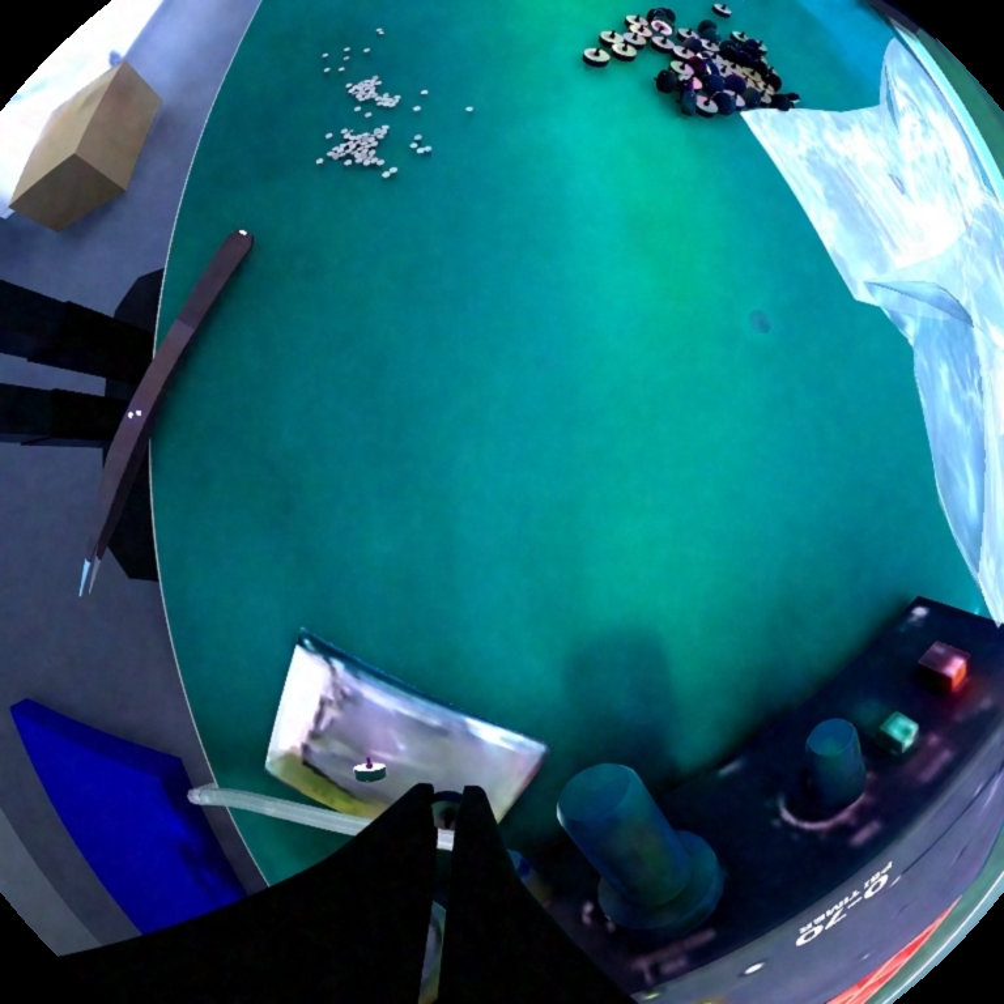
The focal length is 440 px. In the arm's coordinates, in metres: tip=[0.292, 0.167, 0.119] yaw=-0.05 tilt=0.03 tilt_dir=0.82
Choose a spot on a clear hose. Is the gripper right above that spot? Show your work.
Clear hose: at (204, 798)
Going straight down, the gripper lands at: (461, 728)
Offset right in the image ≈ -0.084 m
Offset up in the image ≈ -0.038 m
Image right, in the arm's axes = (cos(yaw), sin(yaw)) = (cos(-0.05), sin(-0.05)) = (0.999, -0.050)
Image up, in the arm's axes = (-sin(yaw), cos(yaw)) = (0.050, 0.999)
Move = offset right × image right + offset up × image up = -0.084 × (0.999, -0.050) + (-0.038) × (0.050, 0.999) = (-0.086, -0.034) m
New position = tip + move = (0.292, 0.167) + (-0.086, -0.034) = (0.206, 0.133) m
Length of the move = √((-0.086)² + (-0.034)²) = 0.092 m
Lined up (within 0.02 m)? 0.092 ≥ 0.02, so no
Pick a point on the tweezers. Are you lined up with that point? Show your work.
Tweezers: at (136, 428)
Going straight down, the gripper lands at: (461, 728)
Offset right in the image ≈ -0.088 m
Offset up in the image ≈ 0.076 m
Image right, in the arm's axes = (cos(yaw), sin(yaw)) = (cos(-0.05), sin(-0.05)) = (0.999, -0.050)
Image up, in the arm's axes = (-sin(yaw), cos(yaw)) = (0.050, 0.999)
Move = offset right × image right + offset up × image up = -0.088 × (0.999, -0.050) + 0.076 × (0.050, 0.999) = (-0.084, 0.080) m
New position = tip + move = (0.292, 0.167) + (-0.084, 0.080) = (0.208, 0.247) m
Length of the move = √((-0.084)² + 0.080²) = 0.116 m
Lined up (within 0.02 m)? 0.116 ≥ 0.02, so no
